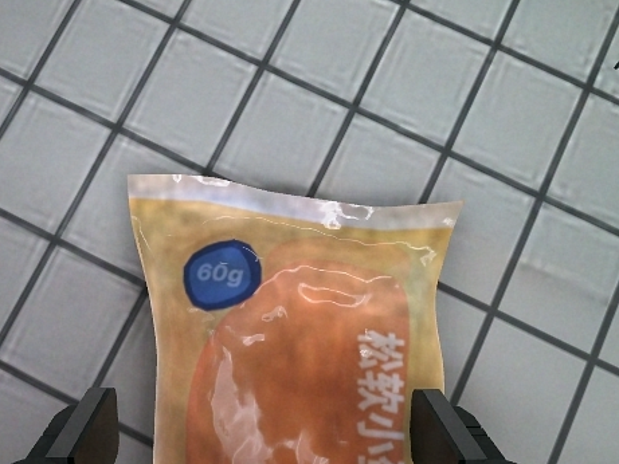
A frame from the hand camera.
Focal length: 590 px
### Guess how far the spot at pixel column 254, row 152 is from the lens.
A) 462 mm
B) 220 mm
C) 972 mm
B)

### How far into the scene is the spot at pixel column 137, row 364, counting from the camera?
A) 203 mm
B) 300 mm
A)

### how far is the spot at pixel column 137, row 364 from the spot at pixel column 618, row 264 in real life
A) 360 mm
B) 731 mm
C) 177 mm
D) 87 mm
C)

### Could you check if the spot at pixel column 618, row 264 is closer to the camera than 400 mm?
A) No
B) Yes
B)

